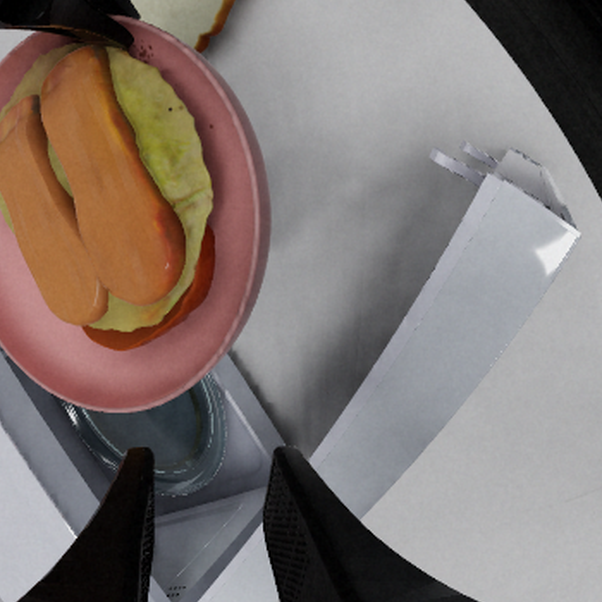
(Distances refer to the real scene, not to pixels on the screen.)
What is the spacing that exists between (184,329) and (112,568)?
199 mm

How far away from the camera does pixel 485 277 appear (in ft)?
0.48

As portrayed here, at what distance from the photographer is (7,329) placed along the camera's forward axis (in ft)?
0.95

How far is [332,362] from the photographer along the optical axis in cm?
47.8

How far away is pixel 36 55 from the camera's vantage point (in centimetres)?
24.5

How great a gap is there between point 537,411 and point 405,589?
38.2cm

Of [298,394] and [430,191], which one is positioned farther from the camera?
[298,394]

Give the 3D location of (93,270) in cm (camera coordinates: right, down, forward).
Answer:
(-10.0, -1.6, 24.1)

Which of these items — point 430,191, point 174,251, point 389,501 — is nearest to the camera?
point 174,251

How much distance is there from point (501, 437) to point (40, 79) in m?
0.43

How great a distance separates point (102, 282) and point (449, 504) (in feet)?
1.27

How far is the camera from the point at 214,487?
0.53 m

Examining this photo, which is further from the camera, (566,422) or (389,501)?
(389,501)

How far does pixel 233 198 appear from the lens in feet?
0.79

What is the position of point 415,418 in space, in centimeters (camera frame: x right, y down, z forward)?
(3.9, 3.8, 17.0)

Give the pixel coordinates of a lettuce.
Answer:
[179, 153]

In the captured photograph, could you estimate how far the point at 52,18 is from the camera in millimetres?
164

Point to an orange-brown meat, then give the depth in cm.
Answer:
(100, 221), 23.2 cm

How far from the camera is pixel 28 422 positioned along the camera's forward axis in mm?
316
